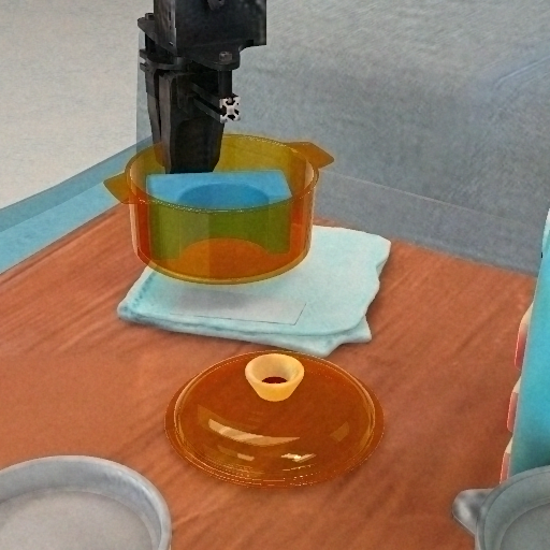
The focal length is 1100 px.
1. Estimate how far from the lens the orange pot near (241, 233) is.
Roughly 0.471 m from the viewpoint.
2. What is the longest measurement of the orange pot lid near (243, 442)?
I'd guess 0.088 m.
